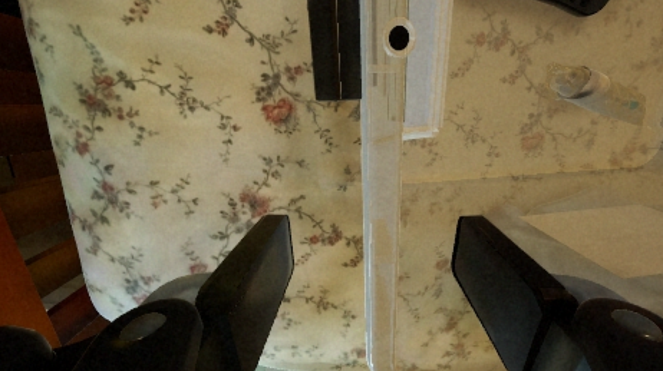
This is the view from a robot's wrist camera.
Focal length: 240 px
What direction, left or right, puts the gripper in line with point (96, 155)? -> left
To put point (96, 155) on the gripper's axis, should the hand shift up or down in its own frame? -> down
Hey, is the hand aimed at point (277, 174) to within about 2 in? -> no
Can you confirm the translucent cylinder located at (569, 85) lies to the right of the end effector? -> yes
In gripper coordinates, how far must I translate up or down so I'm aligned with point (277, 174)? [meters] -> down: 0.038 m
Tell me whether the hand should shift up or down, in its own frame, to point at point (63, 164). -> down
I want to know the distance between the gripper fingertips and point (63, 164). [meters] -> 0.432 m
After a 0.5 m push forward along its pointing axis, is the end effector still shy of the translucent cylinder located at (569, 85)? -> no
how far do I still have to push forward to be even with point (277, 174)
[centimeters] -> 22.6 cm
